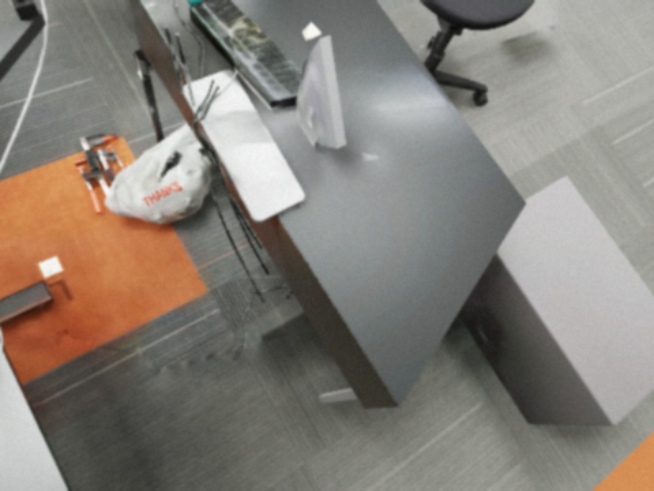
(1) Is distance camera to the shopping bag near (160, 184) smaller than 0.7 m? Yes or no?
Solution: No.
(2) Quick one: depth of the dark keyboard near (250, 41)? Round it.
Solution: Approx. 1.0 m.
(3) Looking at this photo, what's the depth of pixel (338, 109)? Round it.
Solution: Approx. 0.9 m.
